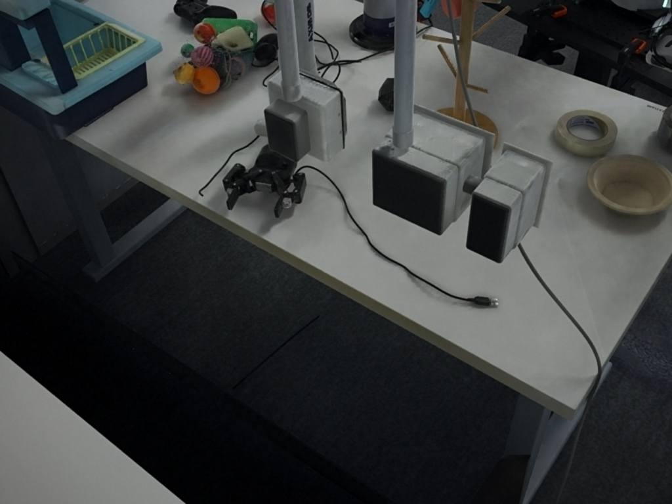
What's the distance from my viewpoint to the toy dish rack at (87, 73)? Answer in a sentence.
The distance from the camera to the toy dish rack at (87, 73) is 1.56 m.
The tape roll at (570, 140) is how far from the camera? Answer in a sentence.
The distance from the camera to the tape roll at (570, 140) comes out to 1.47 m.
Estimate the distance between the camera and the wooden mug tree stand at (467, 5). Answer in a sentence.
From the lens, the wooden mug tree stand at (467, 5) is about 1.31 m away.
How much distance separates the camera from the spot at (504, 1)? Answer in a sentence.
Seen from the camera, the spot at (504, 1) lies at a depth of 1.83 m.
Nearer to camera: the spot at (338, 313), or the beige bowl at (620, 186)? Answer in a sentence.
Between the spot at (338, 313) and the beige bowl at (620, 186), the one that comes first in depth is the beige bowl at (620, 186).
